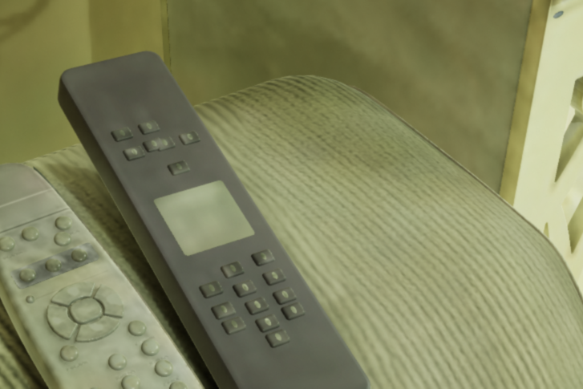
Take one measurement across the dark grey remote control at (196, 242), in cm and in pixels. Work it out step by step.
Real size ~ 5.2 cm
Edge pixels: (153, 271), (255, 205)
Size in the image = sqrt((255 - 153)**2 + (271 - 205)**2) = 121 px
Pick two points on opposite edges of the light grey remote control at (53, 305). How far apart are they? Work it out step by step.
Real size ~ 4.8 cm
Edge pixels: (16, 331), (116, 262)
Size in the image = sqrt((116 - 16)**2 + (331 - 262)**2) = 121 px
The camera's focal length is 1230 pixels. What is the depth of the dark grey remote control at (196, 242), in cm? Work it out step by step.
Distance = focal length * real size / size in the image = 1230 * 5.2 / 121 = 52.9 cm
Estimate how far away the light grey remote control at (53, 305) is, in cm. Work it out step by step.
Distance = focal length * real size / size in the image = 1230 * 4.8 / 121 = 48.8 cm
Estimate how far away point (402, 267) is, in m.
0.54
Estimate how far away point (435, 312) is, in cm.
52.2
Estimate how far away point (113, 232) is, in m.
0.54
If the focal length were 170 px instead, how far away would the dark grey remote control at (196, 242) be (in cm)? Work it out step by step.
Distance = focal length * real size / size in the image = 170 * 5.2 / 121 = 7.3 cm
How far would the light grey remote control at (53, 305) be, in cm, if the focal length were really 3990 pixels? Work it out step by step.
Distance = focal length * real size / size in the image = 3990 * 4.8 / 121 = 158.3 cm
